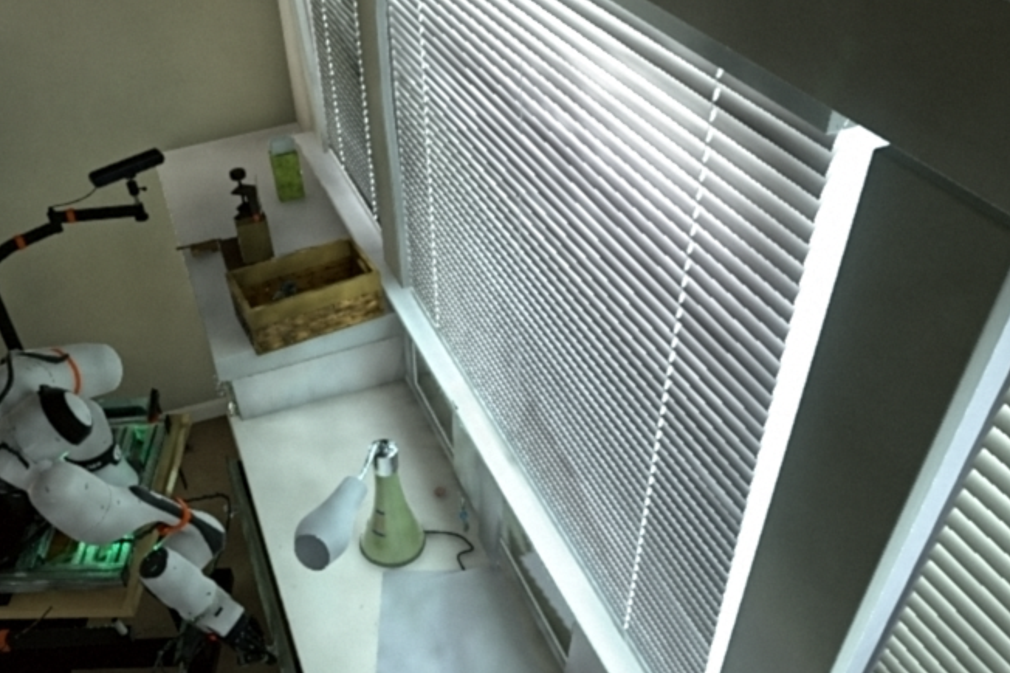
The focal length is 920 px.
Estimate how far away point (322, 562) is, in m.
1.505
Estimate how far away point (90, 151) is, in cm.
279.5
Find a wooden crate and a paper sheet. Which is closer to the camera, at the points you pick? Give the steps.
Wooden crate: pixel (353, 295), depth ≈ 204.9 cm
Paper sheet: pixel (484, 672), depth ≈ 165.5 cm
Compare the depths: 165.5 < 204.9
Closer: paper sheet
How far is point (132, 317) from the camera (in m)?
3.200
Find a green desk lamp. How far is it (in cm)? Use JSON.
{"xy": [332, 521], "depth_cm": 148.5}
